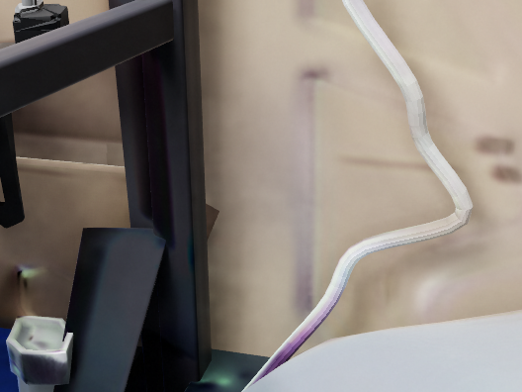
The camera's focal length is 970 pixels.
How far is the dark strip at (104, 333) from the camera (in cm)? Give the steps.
Physical span: about 4.7 cm
Edge pixels: (65, 327), (139, 340)
Span in pixels = sqrt((139 - 65)^2 + (340 - 327)^2) = 75 px
Distance from the camera = focal length * physical span / span in pixels = 970 * 4.7 / 75 = 60.8 cm
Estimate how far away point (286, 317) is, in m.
0.636
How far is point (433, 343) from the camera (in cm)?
51.6
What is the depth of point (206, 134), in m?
0.596
